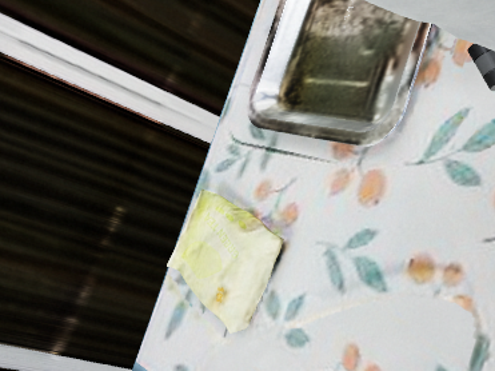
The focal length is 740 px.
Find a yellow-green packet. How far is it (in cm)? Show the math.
Location: (222, 251)
Edges: (203, 304), (246, 211)
Size in the image = √((246 - 203)² + (304 - 211)²) = 102 px
Real size ≈ 9.1 cm
Distance = focal length × real size / size in the image = 740 × 9.1 / 102 = 66.0 cm
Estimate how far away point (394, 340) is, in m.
0.505
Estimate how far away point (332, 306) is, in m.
0.555
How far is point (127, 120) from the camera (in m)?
1.133
